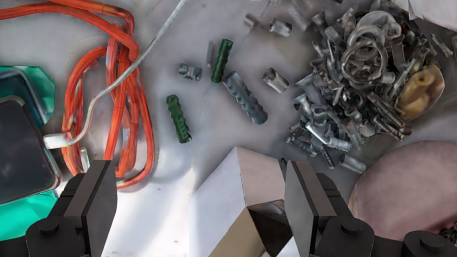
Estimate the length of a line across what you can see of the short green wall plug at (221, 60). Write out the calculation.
True span ≈ 3.0 cm
Edge pixels: (215, 82), (228, 39)
Apparent span = sqrt((228 - 215)^2 + (82 - 39)^2) = 45 px
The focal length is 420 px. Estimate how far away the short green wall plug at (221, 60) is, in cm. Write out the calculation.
Depth = focal length * true span / apparent span = 420 * 3.0 / 45 = 28.0 cm
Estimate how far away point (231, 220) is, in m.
0.239
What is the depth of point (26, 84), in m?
0.289
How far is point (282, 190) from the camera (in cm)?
27.1
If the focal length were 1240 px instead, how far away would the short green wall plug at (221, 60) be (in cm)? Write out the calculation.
Depth = focal length * true span / apparent span = 1240 * 3.0 / 45 = 82.7 cm
